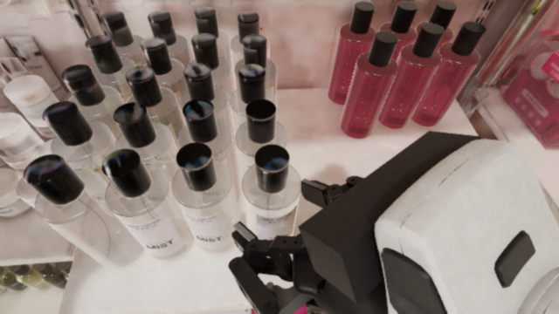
**How far from the spot at pixel (332, 270) is the clear bottle @ (210, 226)? Measure in cm. Round it.**
19 cm

**depth from camera for the clear bottle @ (210, 226)
Measure in cm. Round it.**
28 cm

**Compute the depth of the spot at pixel (332, 270) in camera coordinates. Measure in cm. Round it.**
11 cm

**From the camera's point of view, how much farther is the spot at pixel (172, 238) than the spot at pixel (467, 271)? Measure in cm. Round it.**
21 cm

**Depth to the spot at pixel (390, 188), please. Measure in cm. Round it.**
12 cm

**Tell me if the spot at pixel (212, 135) is farther away than the spot at pixel (527, 175).**
Yes

**Guess how far the spot at pixel (554, 309) is from the lens. Measure in cm. Round it.**
9 cm

